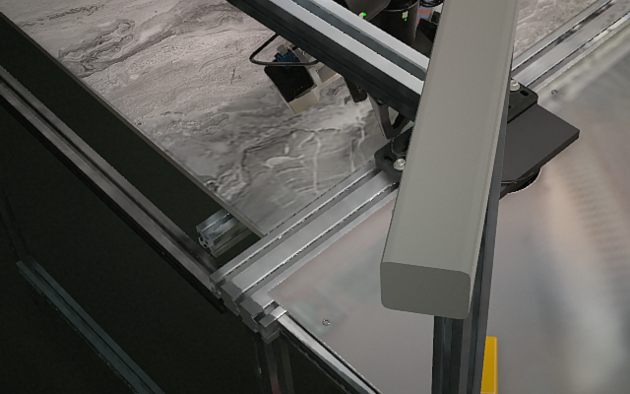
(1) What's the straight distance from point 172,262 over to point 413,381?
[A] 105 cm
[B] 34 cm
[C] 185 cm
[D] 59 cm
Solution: B
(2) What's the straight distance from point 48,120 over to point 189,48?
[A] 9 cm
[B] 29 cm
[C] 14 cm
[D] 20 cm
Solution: D
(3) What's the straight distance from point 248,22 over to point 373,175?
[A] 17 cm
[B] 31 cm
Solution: B
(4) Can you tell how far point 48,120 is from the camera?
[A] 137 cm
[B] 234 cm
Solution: A
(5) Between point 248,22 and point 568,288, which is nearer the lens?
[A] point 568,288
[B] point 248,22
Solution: A
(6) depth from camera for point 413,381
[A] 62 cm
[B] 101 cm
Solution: B
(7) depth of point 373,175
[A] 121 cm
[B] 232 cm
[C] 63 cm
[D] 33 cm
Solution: A
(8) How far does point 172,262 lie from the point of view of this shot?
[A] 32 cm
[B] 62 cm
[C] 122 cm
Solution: C
